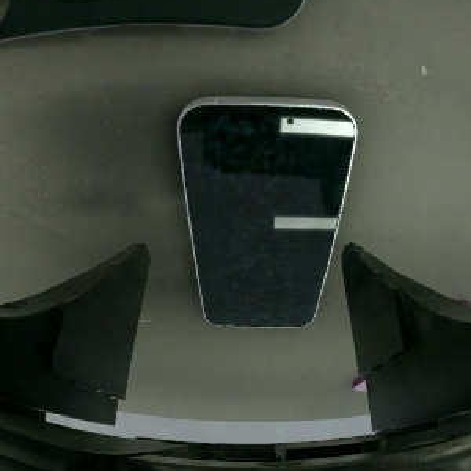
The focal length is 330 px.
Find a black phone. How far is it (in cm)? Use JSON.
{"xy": [284, 160], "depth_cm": 13.1}
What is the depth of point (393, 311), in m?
0.091
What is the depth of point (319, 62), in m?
0.115
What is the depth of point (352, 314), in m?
0.131
